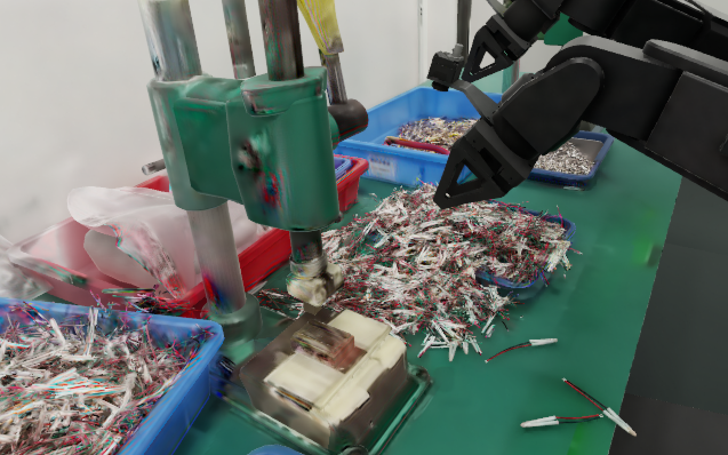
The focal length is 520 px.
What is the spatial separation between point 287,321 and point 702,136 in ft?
1.196

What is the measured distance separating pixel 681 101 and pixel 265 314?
0.386 m

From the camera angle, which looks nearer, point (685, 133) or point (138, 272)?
point (685, 133)

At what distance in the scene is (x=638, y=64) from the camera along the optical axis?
39.0cm

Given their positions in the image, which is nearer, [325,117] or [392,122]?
[325,117]

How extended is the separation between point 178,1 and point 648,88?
349 millimetres

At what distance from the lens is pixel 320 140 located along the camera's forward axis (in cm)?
32.0

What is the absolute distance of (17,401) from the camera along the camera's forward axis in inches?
14.40

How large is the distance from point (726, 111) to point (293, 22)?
294 millimetres

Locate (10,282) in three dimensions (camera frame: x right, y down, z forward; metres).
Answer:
(-0.358, 0.056, 0.530)

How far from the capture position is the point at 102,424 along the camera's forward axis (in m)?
0.350

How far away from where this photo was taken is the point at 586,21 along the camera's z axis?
0.666 m

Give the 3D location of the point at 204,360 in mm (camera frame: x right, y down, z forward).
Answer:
(-117, 97, 385)

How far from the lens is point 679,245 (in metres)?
2.018

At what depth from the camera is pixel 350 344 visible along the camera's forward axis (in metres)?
0.405

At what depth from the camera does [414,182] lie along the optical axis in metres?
0.784

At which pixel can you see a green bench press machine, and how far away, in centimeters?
[348,359], 40.1 centimeters

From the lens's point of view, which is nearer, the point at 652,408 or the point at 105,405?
the point at 105,405
